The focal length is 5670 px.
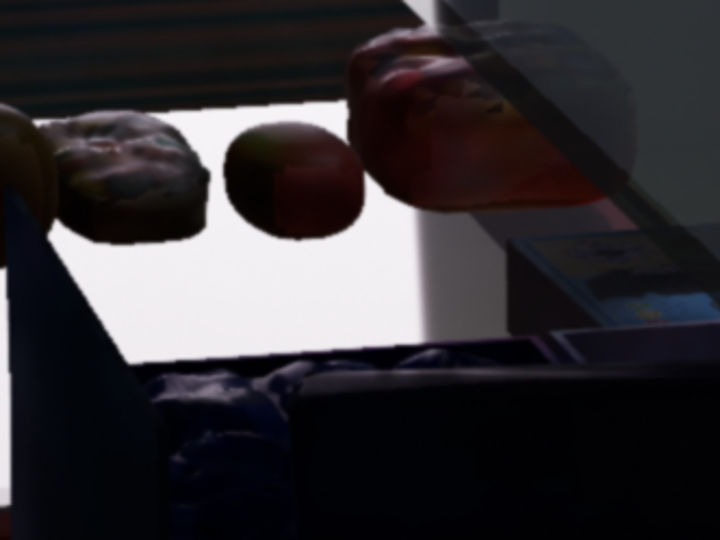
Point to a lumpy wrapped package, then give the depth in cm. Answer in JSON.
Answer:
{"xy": [107, 161], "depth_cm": 178.5}

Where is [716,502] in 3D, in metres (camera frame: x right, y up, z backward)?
(0.065, -0.042, -1.027)

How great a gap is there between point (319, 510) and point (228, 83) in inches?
36.29

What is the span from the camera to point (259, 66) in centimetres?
195.0

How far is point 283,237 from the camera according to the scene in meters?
1.78

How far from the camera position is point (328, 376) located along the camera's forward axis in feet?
3.42

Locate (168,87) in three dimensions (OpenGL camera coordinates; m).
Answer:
(-0.066, 0.062, -1.944)

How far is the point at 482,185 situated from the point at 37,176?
0.485ft

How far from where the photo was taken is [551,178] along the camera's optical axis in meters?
1.79

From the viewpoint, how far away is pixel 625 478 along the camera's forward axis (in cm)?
102.8

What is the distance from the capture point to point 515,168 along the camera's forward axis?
1.79m

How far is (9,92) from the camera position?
193.1 cm

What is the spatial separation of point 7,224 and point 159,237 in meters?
0.63

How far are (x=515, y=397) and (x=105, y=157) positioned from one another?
0.77 metres

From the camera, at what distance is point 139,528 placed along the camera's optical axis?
997mm
